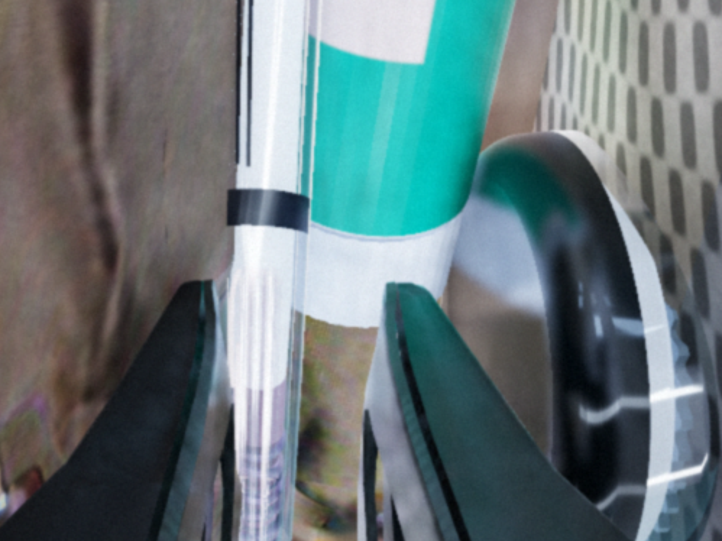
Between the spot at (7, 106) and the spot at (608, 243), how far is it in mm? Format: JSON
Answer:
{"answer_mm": 57}
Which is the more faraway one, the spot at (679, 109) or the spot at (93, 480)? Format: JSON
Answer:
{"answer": "spot at (679, 109)"}
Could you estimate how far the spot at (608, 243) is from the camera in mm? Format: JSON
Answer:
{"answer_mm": 108}
